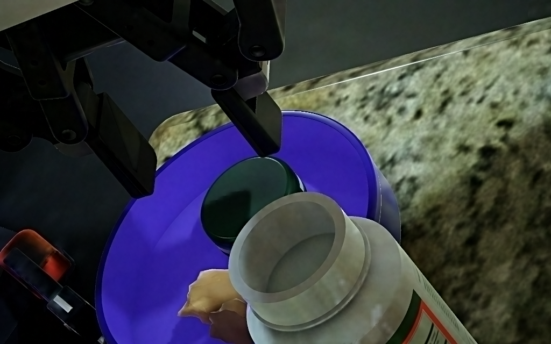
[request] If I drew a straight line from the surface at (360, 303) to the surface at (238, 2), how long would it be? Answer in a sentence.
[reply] I'd say 11.5 centimeters.
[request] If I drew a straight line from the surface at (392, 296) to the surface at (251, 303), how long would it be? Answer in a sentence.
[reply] I'd say 4.0 centimeters.
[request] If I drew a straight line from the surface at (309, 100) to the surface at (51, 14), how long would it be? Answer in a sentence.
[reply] I'd say 15.2 centimeters.
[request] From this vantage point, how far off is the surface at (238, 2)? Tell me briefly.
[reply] Looks like 55.8 centimeters.
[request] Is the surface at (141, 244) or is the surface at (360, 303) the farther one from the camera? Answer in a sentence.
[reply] It would be the surface at (141, 244).
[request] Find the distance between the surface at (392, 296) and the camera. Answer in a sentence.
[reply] The camera is 49.9 centimeters from the surface at (392, 296).
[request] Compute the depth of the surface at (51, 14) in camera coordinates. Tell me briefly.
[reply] About 56.8 centimeters.
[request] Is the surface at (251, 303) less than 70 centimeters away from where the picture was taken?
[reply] yes
